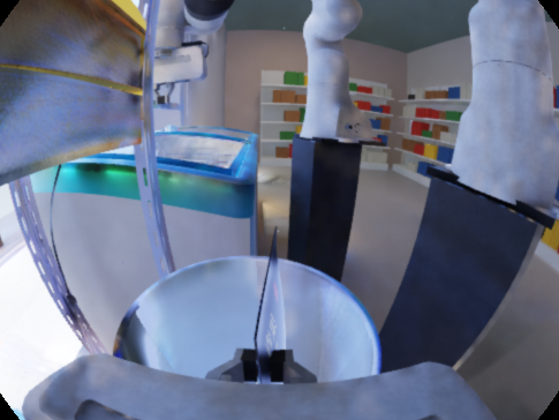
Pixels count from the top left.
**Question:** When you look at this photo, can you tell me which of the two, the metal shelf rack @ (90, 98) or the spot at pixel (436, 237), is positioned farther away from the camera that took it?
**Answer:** spot at pixel (436, 237)

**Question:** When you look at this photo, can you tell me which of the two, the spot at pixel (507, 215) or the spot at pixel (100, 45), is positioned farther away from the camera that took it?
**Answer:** spot at pixel (507, 215)

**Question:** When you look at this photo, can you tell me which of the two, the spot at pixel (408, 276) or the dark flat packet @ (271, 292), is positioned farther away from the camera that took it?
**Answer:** spot at pixel (408, 276)

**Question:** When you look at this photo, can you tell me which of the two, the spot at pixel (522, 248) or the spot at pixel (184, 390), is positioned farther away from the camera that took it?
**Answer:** spot at pixel (522, 248)

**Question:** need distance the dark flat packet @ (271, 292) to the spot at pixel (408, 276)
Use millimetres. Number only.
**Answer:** 219

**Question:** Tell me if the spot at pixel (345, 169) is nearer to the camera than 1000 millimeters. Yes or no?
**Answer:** Yes.

